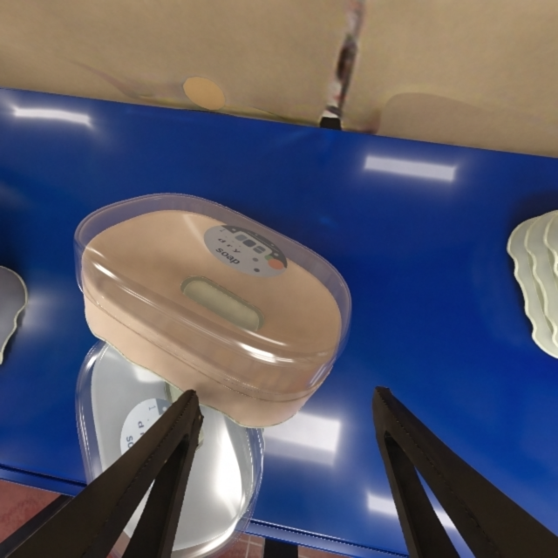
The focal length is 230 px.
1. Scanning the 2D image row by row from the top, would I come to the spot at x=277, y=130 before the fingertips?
yes
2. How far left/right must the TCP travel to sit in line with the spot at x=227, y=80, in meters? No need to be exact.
0.06 m to the left
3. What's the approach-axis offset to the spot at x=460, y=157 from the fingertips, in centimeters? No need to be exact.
about 21 cm
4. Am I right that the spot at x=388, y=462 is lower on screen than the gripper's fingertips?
yes
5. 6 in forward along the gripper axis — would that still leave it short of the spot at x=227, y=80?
yes
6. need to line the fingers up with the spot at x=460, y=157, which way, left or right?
right
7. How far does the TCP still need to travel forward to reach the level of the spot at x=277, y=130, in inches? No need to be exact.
about 9 in
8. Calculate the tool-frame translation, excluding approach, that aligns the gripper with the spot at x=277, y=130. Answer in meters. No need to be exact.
0.01 m to the left; 0.12 m up
